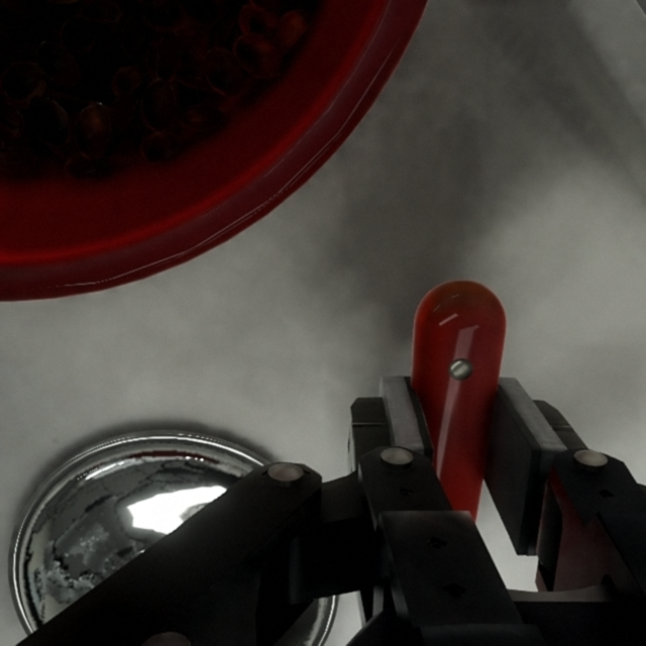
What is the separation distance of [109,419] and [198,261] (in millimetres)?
51

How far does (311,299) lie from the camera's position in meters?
0.198

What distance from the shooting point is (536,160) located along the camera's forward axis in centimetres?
18.8

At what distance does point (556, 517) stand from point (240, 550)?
0.180ft

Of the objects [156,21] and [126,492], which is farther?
[126,492]

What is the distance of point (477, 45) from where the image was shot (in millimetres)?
181

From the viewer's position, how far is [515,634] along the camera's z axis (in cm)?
7.6

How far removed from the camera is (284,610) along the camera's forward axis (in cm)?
12.0

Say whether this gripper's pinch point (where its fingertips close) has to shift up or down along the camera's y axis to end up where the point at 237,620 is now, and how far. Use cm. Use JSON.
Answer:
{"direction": "down", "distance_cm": 1.9}

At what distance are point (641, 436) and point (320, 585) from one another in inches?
4.89

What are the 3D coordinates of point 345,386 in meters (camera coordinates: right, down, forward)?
(0.006, 0.017, 0.204)

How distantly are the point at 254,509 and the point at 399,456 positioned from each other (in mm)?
26

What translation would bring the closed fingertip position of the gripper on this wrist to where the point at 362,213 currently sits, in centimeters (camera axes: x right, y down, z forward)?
(-1.7, -4.9, 2.2)

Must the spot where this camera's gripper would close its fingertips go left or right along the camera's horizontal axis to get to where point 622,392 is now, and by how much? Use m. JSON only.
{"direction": "right", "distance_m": 0.053}

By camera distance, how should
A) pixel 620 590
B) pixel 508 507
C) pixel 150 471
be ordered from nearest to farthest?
pixel 620 590, pixel 508 507, pixel 150 471

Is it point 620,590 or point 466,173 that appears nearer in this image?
point 620,590

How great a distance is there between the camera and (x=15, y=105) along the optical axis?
6.44 inches

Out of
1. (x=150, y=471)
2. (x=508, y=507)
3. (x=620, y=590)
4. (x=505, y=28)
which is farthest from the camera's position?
(x=150, y=471)

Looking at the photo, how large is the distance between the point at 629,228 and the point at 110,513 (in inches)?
6.04

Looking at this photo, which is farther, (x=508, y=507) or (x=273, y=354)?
(x=273, y=354)

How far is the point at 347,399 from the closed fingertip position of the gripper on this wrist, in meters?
0.040

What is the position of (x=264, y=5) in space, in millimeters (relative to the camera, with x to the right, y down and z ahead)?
(-11, -61, 146)

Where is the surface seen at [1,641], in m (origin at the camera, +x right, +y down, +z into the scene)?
(-0.096, 0.095, 0.228)

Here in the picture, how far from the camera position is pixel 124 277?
0.137 metres

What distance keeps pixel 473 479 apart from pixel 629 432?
0.067 meters

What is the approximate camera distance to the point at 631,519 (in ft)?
0.333

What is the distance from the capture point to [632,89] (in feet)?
0.524
